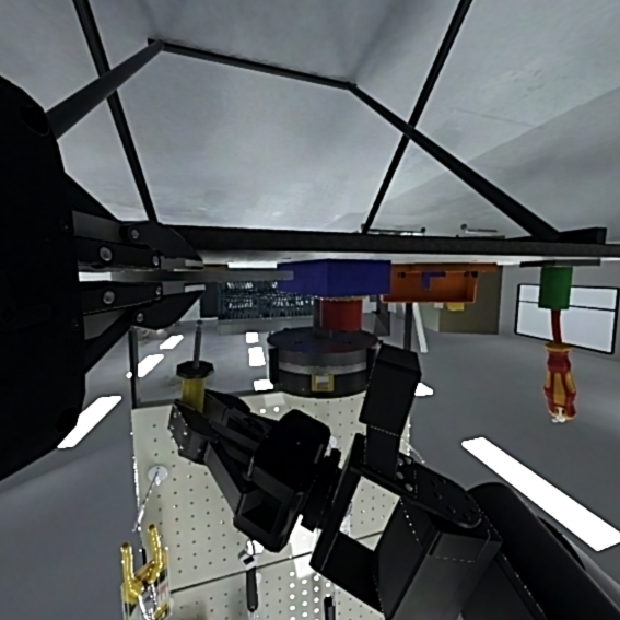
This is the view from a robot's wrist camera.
From the camera, how far is the probe near (x=194, y=378)? I need it in centimetres. -> It's about 22.6cm away.
Between the red cylinder near (x=346, y=314) and the yellow pliers near (x=149, y=583), which is nearer the lens? -> The red cylinder is closer.
Estimate the distance from the camera to the disc near (x=143, y=277). I need it in centimetres. -> 14.2cm.
